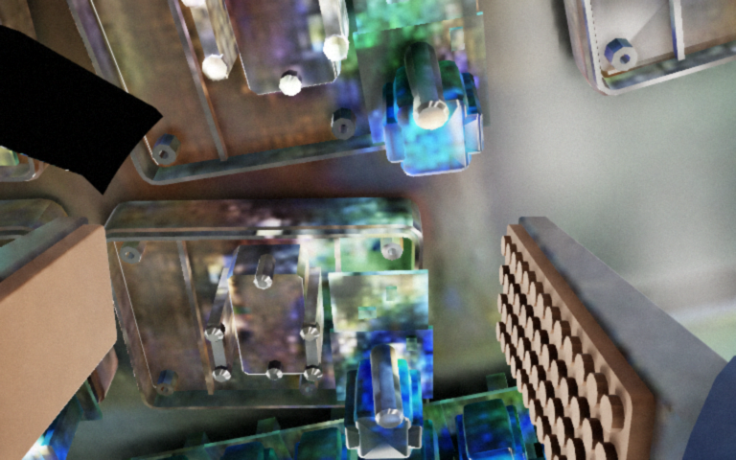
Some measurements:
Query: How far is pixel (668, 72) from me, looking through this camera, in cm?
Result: Close to 17 centimetres.
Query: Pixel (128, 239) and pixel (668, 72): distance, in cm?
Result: Approximately 15 centimetres.
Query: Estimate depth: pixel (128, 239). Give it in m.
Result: Depth: 0.19 metres.
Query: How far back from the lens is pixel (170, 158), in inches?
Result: Around 7 inches.
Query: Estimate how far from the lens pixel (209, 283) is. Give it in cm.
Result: Somewhere near 21 centimetres.
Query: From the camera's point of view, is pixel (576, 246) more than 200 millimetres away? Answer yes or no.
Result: No
